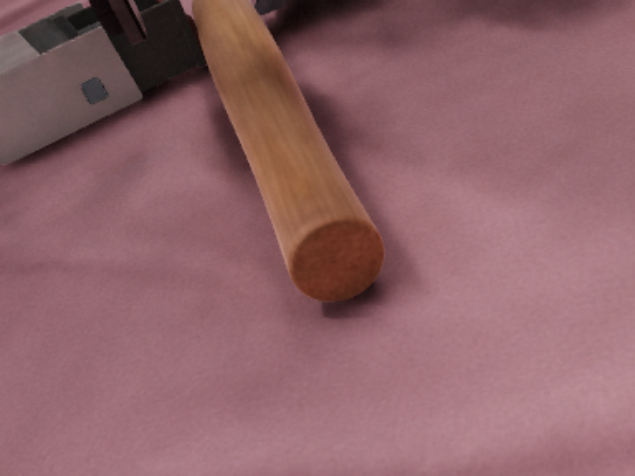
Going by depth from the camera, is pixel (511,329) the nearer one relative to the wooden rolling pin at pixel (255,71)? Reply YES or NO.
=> YES
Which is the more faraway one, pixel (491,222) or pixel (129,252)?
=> The more distant is pixel (129,252).
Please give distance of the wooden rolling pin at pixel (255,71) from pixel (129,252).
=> That's roughly 7.9 centimeters.
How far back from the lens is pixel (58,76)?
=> Roughly 41.8 centimeters.
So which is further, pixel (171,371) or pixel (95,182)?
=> It would be pixel (95,182).
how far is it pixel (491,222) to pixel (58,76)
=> ~22.3 centimeters
